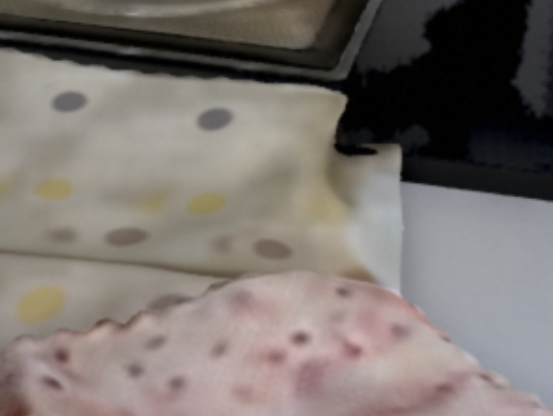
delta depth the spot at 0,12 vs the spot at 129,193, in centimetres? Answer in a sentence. The gap is 10.7cm.
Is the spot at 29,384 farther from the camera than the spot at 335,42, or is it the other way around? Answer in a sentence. The spot at 335,42 lies farther out.
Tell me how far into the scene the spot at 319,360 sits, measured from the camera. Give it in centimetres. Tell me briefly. Approximately 44.6cm.
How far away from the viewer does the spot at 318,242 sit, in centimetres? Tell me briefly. Roughly 50.9cm from the viewpoint.
